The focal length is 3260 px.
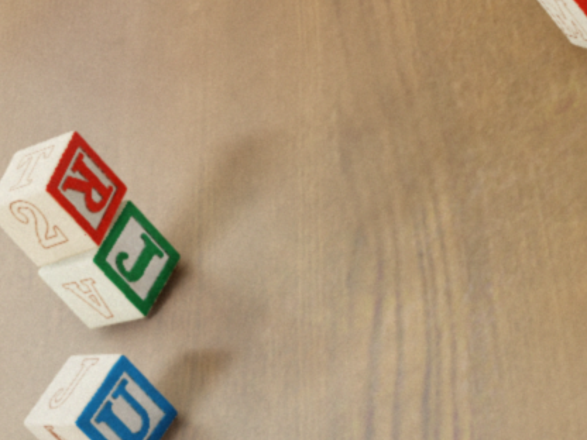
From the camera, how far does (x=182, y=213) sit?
3.845 ft

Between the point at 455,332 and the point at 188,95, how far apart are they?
0.277 m

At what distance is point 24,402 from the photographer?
114.4 cm

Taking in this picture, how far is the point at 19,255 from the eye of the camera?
4.052ft

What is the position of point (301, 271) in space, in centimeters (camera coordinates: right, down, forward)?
(0.3, 1.7, 108.4)

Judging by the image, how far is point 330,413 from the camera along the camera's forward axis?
3.297 feet

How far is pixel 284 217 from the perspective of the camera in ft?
3.673

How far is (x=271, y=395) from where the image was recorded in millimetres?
1037

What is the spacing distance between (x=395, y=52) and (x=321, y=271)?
0.115m

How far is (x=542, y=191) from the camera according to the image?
102.1cm

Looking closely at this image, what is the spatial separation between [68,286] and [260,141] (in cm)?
9.4

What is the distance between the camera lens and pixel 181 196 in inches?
46.57

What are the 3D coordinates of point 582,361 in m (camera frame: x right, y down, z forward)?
(0.083, 0.041, 0.936)

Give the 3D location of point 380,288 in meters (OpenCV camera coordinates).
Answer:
(0.028, 0.022, 1.042)

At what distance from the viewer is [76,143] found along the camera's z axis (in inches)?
44.07
